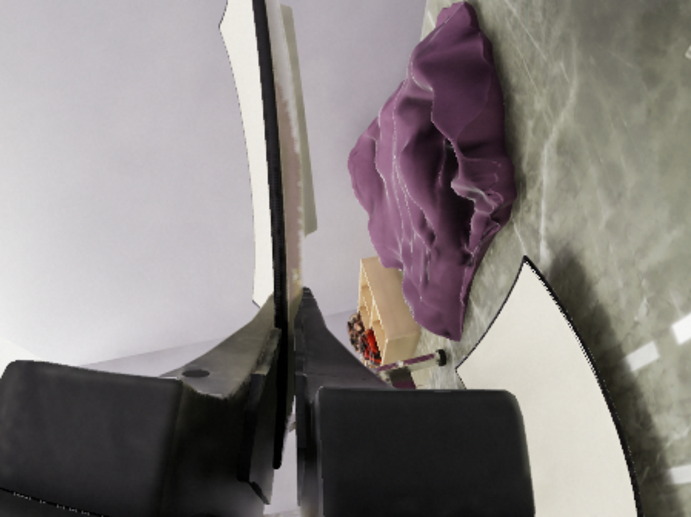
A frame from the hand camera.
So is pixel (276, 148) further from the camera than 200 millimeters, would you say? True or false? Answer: False.
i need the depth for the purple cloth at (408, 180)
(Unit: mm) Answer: About 380 millimeters.
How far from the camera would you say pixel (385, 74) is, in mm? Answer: About 498 millimeters.
